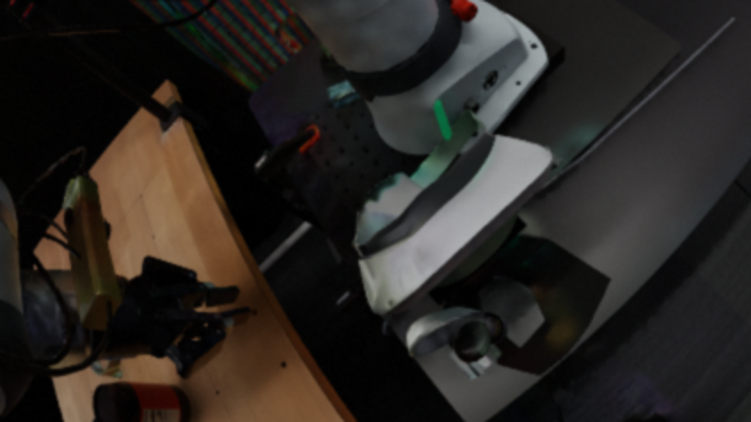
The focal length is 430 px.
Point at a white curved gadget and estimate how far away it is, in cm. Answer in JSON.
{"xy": [434, 238], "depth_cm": 24.6}
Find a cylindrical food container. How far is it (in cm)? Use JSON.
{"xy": [150, 403], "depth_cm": 38.7}
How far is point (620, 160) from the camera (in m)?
0.46
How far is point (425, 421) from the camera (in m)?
1.13
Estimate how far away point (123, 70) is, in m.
0.73
